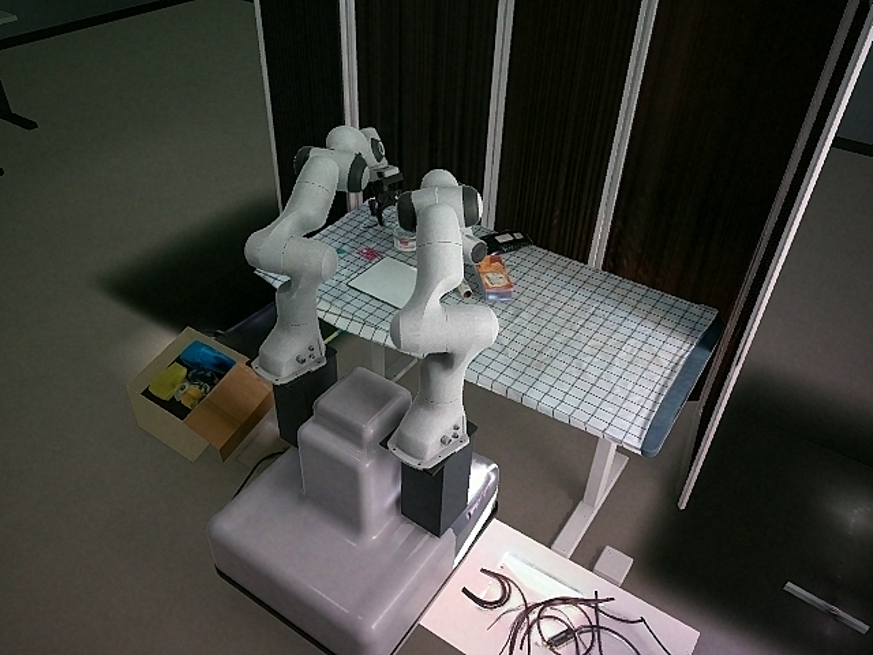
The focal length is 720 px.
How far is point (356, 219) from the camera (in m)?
2.729
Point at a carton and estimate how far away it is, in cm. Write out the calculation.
Pixel: (251, 392)
Edges: (160, 440), (238, 353)
Size in the image = sqrt((238 - 160)^2 + (440 - 353)^2) = 117 px
True size: about 44.5 cm
Depth = focal length * true size / size in the image = 720 * 44.5 / 117 = 273.8 cm
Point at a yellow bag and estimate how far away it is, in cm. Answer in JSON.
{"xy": [171, 381], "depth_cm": 278.8}
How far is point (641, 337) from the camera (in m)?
2.223
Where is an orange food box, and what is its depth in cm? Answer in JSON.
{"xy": [484, 272], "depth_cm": 238.4}
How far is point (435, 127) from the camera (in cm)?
290.1
